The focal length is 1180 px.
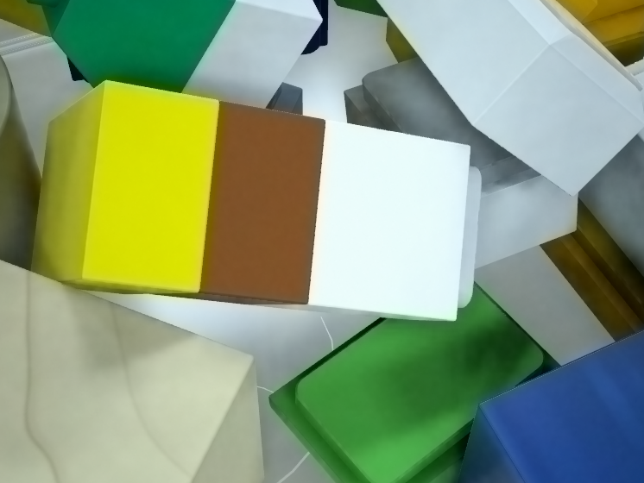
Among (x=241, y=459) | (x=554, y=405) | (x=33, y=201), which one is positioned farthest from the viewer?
(x=33, y=201)

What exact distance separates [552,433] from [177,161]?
74mm

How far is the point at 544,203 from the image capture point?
24.3 cm

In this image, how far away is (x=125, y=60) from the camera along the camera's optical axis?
0.21 meters

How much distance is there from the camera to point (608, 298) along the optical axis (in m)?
0.25

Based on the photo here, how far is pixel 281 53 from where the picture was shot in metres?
0.22

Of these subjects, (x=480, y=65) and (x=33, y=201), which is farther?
(x=33, y=201)

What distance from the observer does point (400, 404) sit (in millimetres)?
217

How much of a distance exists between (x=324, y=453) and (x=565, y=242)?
7.5cm

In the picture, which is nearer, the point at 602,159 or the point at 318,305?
the point at 318,305

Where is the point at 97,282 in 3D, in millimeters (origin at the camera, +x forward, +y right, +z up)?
(189, -36, -7)

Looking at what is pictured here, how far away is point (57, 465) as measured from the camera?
18.1 centimetres

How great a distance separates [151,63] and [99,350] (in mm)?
54

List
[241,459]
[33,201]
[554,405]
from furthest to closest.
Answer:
[33,201] → [241,459] → [554,405]

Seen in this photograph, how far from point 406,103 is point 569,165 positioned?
4.6cm

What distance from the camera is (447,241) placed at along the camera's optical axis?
211 millimetres

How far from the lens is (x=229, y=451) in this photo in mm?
197

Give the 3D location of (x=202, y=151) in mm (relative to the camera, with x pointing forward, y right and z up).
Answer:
(193, -20, 15)

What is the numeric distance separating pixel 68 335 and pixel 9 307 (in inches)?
0.46

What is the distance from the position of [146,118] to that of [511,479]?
81mm

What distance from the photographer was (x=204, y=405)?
18.7cm

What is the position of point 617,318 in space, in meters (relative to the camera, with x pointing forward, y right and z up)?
(0.247, 0.062, -0.016)
